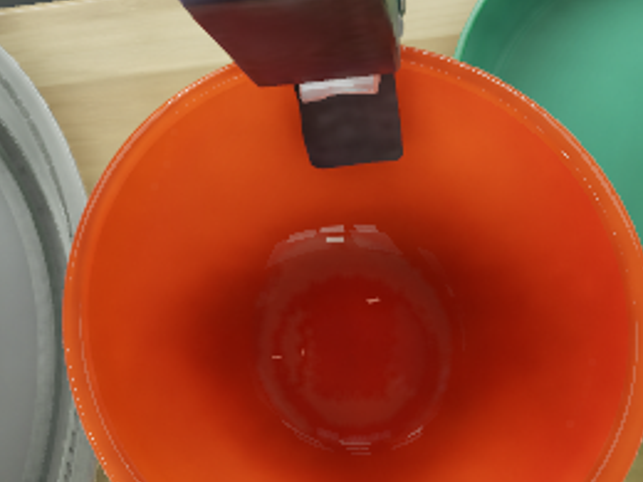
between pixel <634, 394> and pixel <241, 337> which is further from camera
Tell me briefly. Pixel <241, 337>, I'd say.
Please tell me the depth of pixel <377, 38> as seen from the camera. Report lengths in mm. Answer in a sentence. It's 146mm away.
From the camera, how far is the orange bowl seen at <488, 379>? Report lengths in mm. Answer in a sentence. I'd estimate 222mm.
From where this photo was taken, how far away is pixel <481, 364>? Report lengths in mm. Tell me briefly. Roughly 225mm from the viewpoint.
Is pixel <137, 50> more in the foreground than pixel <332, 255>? no
